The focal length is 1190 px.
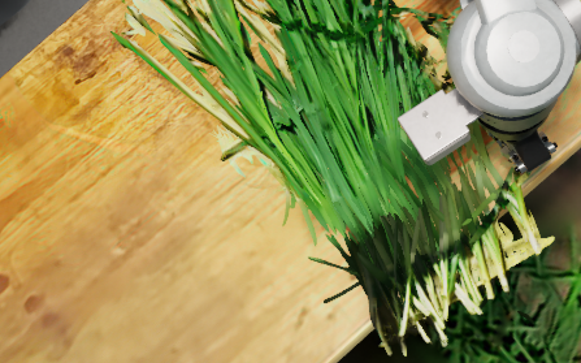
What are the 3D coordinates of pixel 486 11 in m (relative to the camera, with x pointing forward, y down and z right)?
(0.820, -0.118, 0.136)

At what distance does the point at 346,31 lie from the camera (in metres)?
1.189

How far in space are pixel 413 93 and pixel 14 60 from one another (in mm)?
614

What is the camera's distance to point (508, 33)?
2.677ft

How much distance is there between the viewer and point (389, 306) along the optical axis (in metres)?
1.121

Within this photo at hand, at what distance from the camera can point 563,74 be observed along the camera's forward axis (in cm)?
83.7

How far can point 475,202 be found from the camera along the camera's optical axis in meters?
1.145

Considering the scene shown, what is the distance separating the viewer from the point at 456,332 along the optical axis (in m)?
1.722

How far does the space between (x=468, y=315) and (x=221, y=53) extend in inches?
26.97

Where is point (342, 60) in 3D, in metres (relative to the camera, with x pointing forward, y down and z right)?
(1.178, -0.120, 0.051)

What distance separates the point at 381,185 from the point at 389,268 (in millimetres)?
81

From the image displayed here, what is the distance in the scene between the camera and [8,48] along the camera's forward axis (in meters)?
1.562

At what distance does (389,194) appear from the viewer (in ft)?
3.787

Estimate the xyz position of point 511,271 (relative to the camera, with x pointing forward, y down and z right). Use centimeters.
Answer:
(172.8, 13.1, 32.3)

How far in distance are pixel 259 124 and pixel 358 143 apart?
101 mm

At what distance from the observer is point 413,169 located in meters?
1.159
